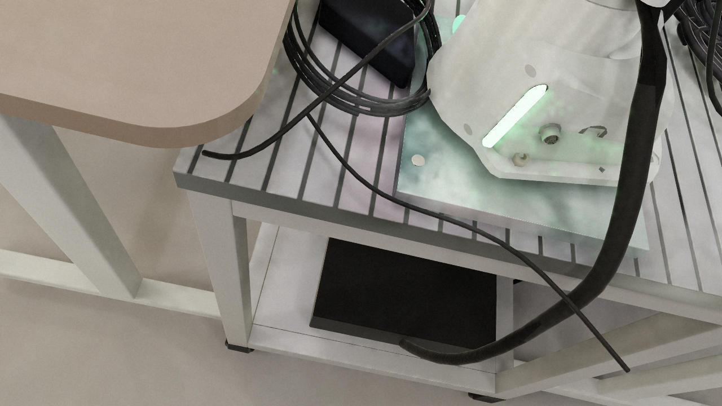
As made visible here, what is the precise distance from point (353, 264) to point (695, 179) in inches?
23.56

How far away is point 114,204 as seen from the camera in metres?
1.125

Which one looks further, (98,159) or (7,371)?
(98,159)

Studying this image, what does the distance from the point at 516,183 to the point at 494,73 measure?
10.5cm

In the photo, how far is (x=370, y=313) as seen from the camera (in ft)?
2.940

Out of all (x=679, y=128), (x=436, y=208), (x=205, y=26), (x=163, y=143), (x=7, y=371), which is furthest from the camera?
(x=7, y=371)

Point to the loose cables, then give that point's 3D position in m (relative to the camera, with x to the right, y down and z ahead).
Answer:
[350, 74], at (-0.008, -0.092, 0.335)

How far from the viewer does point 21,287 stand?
3.276ft

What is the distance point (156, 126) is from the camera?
0.718 feet

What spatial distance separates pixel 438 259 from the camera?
0.452 meters

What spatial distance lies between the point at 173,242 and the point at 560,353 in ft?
2.806

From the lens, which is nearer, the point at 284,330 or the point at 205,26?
the point at 205,26

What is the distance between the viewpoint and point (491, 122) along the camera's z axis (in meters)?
0.372

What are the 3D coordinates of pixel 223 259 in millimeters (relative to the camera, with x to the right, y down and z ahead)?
(-159, 65, 544)

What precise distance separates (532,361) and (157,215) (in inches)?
34.89

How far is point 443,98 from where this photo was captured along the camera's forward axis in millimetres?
401

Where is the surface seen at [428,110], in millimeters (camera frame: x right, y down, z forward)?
(62, -85, 432)

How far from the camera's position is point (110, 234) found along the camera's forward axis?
77.4cm
